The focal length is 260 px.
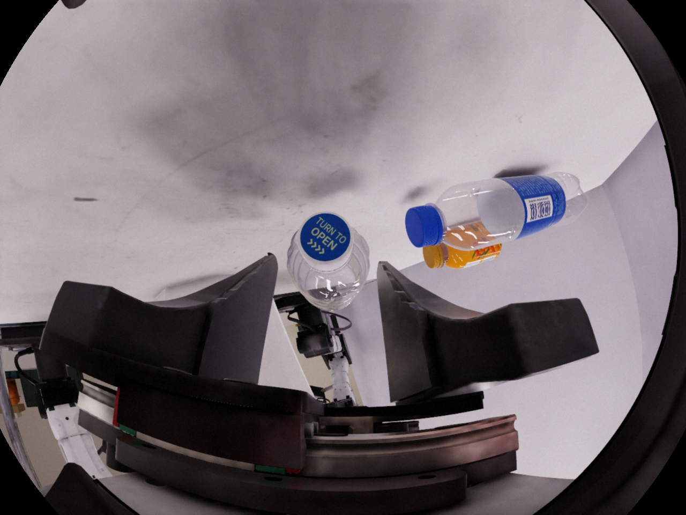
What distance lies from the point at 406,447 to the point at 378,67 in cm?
10.1

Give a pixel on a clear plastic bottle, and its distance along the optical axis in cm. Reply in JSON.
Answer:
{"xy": [342, 284], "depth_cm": 17.0}

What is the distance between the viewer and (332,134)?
0.10 m

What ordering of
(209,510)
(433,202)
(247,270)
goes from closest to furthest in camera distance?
(209,510) → (247,270) → (433,202)

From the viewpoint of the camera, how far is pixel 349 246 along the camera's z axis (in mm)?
136

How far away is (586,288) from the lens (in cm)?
46.4

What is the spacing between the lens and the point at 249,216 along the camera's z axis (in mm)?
157

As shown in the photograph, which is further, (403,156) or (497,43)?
(403,156)

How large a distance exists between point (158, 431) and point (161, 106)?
0.278 feet

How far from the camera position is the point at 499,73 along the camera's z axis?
0.08m

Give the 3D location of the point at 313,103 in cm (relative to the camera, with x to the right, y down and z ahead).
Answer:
(-1.0, -5.5, 8.4)

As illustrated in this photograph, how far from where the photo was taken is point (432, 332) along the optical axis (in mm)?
71

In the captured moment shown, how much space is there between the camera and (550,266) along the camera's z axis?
0.53 m

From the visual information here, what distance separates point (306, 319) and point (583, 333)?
639 millimetres

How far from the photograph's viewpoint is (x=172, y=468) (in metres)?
0.02

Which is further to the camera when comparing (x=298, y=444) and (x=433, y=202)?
(x=433, y=202)

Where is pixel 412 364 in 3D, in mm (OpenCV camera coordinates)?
(23, 35, 79)

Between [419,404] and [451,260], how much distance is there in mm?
311
